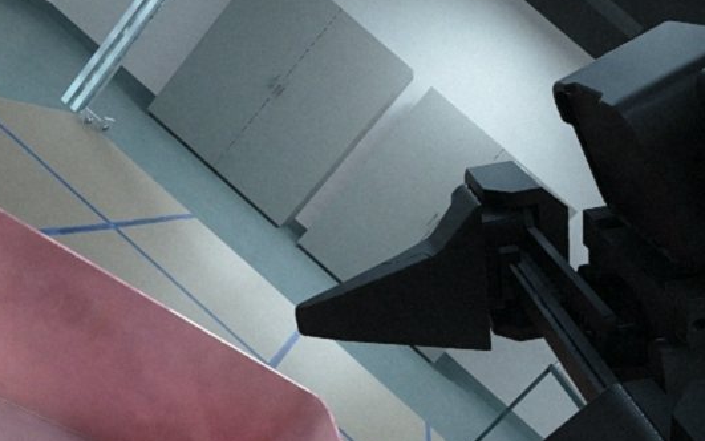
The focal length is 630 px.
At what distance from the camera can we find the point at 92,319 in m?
0.358

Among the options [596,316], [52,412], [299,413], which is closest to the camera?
[596,316]

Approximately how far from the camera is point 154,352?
14.84 inches

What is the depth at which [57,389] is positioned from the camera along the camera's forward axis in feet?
1.196

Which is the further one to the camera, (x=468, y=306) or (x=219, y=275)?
(x=219, y=275)

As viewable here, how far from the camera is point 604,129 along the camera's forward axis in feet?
0.527

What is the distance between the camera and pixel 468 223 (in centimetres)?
21.9

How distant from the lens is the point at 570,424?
4.96 inches

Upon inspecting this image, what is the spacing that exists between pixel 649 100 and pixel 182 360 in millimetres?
320

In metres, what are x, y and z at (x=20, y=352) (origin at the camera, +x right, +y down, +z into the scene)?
(-0.190, 0.076, 0.350)

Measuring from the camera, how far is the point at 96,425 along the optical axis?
380mm

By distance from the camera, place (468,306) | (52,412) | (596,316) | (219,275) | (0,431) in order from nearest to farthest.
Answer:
(596,316), (468,306), (0,431), (52,412), (219,275)

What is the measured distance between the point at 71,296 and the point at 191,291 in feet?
1.189

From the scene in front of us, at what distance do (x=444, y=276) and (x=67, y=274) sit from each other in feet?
0.744

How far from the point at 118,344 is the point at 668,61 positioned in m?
0.325

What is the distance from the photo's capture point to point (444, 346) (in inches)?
9.23

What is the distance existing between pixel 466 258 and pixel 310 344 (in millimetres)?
658

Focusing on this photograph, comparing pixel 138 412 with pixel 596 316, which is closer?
pixel 596 316

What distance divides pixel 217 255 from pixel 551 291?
723 mm

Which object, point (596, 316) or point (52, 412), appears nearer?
point (596, 316)

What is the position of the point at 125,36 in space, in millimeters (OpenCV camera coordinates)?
(-341, -276, 945)

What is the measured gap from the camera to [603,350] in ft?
0.578

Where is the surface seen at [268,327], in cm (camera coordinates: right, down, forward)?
(-10.7, 13.6, 79.4)
